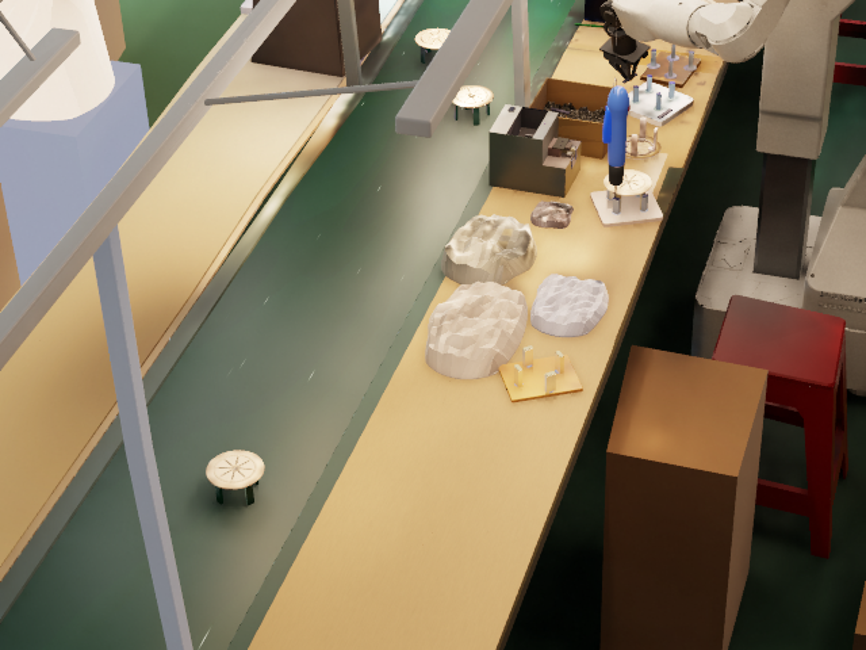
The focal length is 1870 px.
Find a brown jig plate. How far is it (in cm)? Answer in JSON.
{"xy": [671, 68], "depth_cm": 468.5}
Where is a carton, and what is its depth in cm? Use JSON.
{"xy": [712, 470], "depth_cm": 380.0}
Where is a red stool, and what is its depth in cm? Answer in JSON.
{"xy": [796, 375], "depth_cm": 420.2}
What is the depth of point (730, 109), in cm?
611.7
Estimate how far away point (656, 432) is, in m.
3.89
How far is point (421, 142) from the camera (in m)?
4.51
